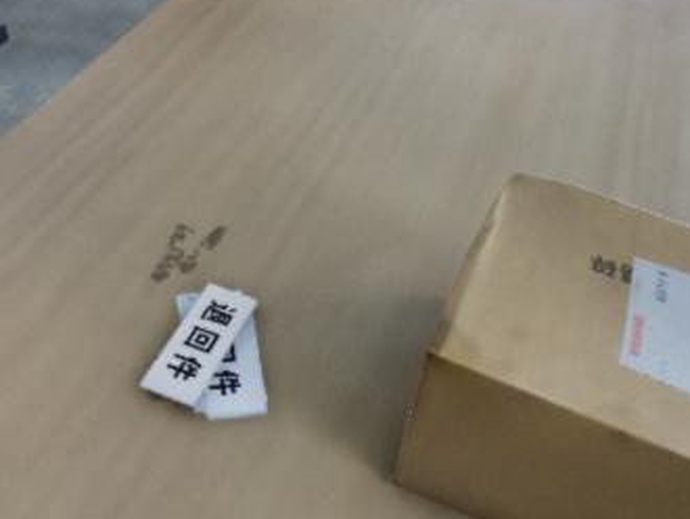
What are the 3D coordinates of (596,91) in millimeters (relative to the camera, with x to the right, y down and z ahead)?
(212, -139, 662)

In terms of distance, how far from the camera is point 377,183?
1.721 feet

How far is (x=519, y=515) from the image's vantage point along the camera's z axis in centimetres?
32.9

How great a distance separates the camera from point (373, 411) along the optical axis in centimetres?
38.2

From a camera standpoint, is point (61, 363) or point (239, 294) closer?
point (61, 363)

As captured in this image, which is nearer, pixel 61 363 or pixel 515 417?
pixel 515 417

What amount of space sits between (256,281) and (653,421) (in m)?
0.24

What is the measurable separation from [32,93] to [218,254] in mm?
1591

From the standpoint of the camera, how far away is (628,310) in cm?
31.3

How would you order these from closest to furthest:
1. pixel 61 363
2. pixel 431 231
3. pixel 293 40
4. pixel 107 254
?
pixel 61 363
pixel 107 254
pixel 431 231
pixel 293 40

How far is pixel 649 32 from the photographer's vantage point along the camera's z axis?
75.9 cm

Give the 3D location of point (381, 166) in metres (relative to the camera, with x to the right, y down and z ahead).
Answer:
(0.025, -0.064, 0.539)

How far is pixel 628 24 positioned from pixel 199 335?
1.896ft

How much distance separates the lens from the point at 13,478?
32.2 cm

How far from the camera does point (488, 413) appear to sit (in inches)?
11.62

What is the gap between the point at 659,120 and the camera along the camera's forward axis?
642 mm

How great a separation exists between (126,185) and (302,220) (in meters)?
0.12

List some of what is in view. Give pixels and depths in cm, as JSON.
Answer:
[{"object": "brown cardboard parcel", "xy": [596, 413], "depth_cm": 27.7}, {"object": "white return label", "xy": [195, 333], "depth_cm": 38.9}]
